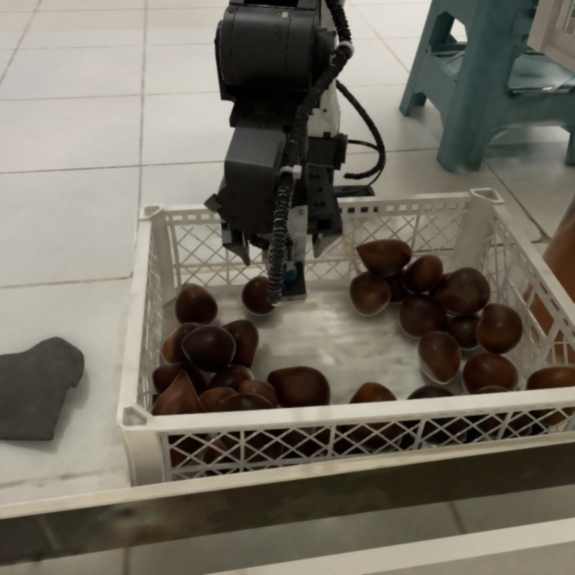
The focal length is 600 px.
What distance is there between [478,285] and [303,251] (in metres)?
0.241

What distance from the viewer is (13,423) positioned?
0.603 m

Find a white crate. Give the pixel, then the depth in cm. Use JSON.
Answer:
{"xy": [334, 352], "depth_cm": 69.7}

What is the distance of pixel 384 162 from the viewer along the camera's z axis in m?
0.904

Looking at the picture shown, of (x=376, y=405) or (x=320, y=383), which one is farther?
(x=320, y=383)

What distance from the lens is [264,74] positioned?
445mm

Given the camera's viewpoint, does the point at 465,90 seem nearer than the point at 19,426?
No

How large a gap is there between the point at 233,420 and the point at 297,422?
5.0 cm

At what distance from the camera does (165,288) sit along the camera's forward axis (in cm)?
73.7

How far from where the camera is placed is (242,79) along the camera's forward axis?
454 mm

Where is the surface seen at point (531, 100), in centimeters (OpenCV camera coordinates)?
(39.7, -30.3, 98.2)

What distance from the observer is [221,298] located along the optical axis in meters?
0.763

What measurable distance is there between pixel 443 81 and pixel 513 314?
1.822ft

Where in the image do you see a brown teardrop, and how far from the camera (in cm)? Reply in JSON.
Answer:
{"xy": [498, 332], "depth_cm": 62.9}

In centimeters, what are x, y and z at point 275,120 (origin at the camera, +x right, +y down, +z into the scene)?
(-0.9, -12.6, 45.6)

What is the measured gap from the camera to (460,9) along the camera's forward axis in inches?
38.55

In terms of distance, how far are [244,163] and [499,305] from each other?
0.364 m

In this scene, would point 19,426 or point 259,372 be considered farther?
point 259,372

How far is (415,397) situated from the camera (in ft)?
1.762

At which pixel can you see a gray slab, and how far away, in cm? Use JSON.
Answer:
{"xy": [39, 411], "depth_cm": 60.7}
